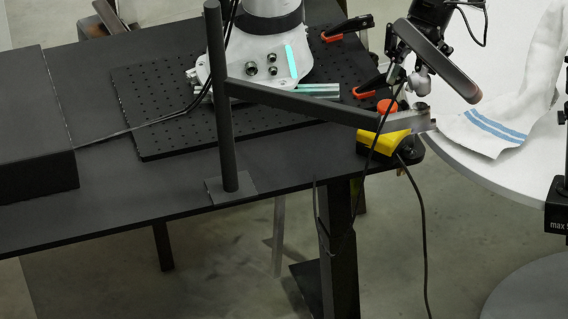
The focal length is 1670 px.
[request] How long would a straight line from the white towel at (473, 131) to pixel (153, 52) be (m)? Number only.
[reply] 0.65
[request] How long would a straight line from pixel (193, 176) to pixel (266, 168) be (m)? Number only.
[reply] 0.13
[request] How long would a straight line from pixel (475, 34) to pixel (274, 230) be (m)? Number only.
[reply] 0.71
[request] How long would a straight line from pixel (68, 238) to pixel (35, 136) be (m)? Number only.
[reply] 0.21
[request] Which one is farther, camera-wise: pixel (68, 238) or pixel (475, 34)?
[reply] pixel (475, 34)
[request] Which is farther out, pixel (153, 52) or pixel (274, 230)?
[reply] pixel (274, 230)
